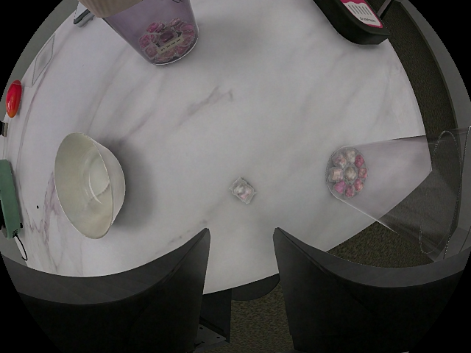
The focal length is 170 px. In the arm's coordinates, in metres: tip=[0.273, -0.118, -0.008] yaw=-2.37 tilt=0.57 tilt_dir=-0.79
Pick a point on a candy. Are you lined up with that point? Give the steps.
Candy: at (242, 191)
Where the gripper would land: (240, 203)
Offset right in the picture: about 0.001 m
Offset up in the picture: about 0.016 m
Picture right, in the arm's axes = (cos(yaw), sin(yaw)) = (cos(-2.37), sin(-2.37)) = (-0.717, -0.697)
Picture up, in the arm's axes = (-sin(yaw), cos(yaw)) = (0.697, -0.717)
Move = offset right * picture right + offset up * picture up = 0.001 * (-0.717, -0.697) + 0.016 * (0.697, -0.717) = (0.010, -0.012) m
Target = tip + move = (0.273, -0.118) + (0.010, -0.012) = (0.283, -0.130) m
Distance to move = sqrt(0.010^2 + (-0.012)^2) = 0.016 m
Lined up (within 0.02 m)? 0.016 < 0.02, so yes
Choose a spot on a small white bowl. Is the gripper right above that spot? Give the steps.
Small white bowl: at (93, 183)
Where the gripper would land: (240, 203)
Offset right in the picture: about -0.202 m
Offset up in the picture: about 0.019 m
Picture right, in the arm's axes = (cos(yaw), sin(yaw)) = (cos(-2.37), sin(-2.37)) = (-0.717, -0.697)
Picture up, in the arm's axes = (-sin(yaw), cos(yaw)) = (0.697, -0.717)
Move = offset right * picture right + offset up * picture up = -0.202 * (-0.717, -0.697) + 0.019 * (0.697, -0.717) = (0.158, 0.127) m
Target = tip + move = (0.273, -0.118) + (0.158, 0.127) = (0.431, 0.009) m
Distance to move = sqrt(0.158^2 + 0.127^2) = 0.203 m
Lined up (within 0.02 m)? 0.203 >= 0.02, so no
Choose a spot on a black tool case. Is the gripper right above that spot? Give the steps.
Black tool case: at (351, 25)
Where the gripper would land: (240, 203)
Offset right in the picture: about 0.146 m
Offset up in the picture: about 0.233 m
Picture right, in the arm's axes = (cos(yaw), sin(yaw)) = (cos(-2.37), sin(-2.37)) = (-0.717, -0.697)
Picture up, in the arm's axes = (-sin(yaw), cos(yaw)) = (0.697, -0.717)
Move = offset right * picture right + offset up * picture up = 0.146 * (-0.717, -0.697) + 0.233 * (0.697, -0.717) = (0.058, -0.269) m
Target = tip + move = (0.273, -0.118) + (0.058, -0.269) = (0.331, -0.387) m
Distance to move = sqrt(0.058^2 + (-0.269)^2) = 0.275 m
Lined up (within 0.02 m)? 0.275 >= 0.02, so no
